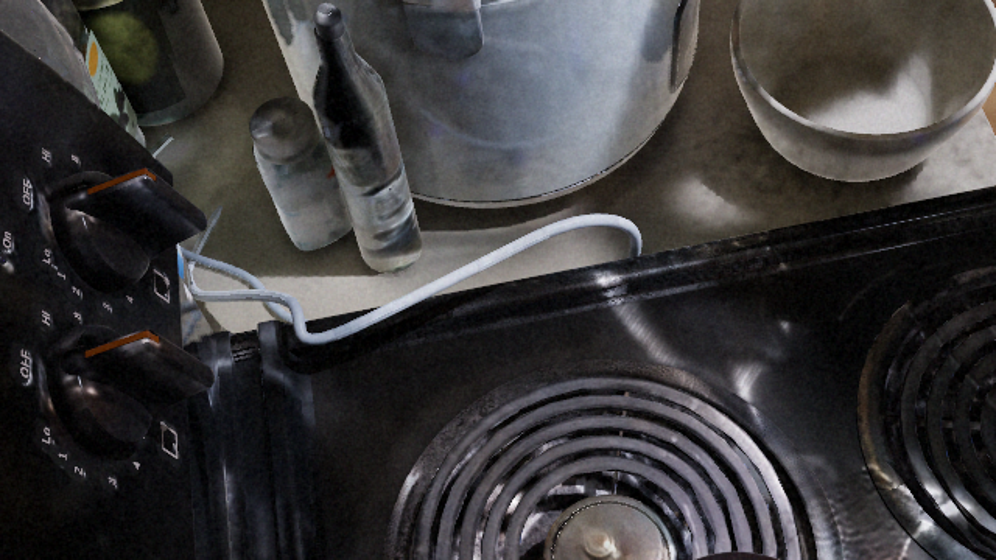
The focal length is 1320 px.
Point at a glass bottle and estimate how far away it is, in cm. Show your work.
Pixel: (338, 83)
Edges: (327, 146), (395, 129)
Apparent size = sqrt((395 - 327)**2 + (146 - 129)**2) = 70 px
Real size ~ 3.7 cm
Distance from the camera = focal length * real size / apparent size = 1320 * 3.7 / 70 = 69.8 cm
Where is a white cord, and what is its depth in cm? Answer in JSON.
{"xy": [480, 266], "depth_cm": 68.9}
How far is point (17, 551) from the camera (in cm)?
40.9
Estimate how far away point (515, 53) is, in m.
0.669
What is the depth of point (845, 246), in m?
0.730
